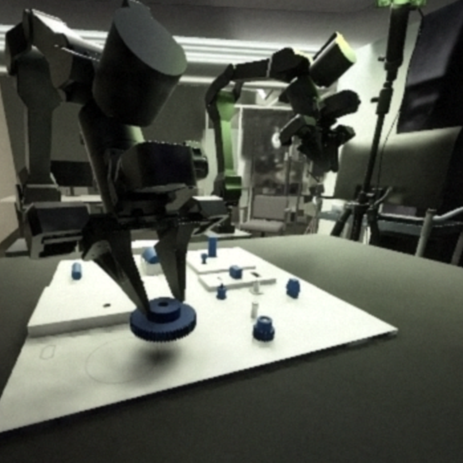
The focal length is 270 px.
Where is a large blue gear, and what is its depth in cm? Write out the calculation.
Location: (166, 325)
Edge pixels: (130, 320), (196, 320)
Size in the image = 196 - 130 = 66 px
Physical size ~ 6.0 cm
Depth = focal length * physical size / size in the image = 270 * 6.0 / 66 = 24.5 cm
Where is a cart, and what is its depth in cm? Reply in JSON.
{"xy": [425, 231], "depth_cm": 117.0}
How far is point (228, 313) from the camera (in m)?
0.325
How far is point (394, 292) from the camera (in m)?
0.416
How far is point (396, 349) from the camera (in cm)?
27.4
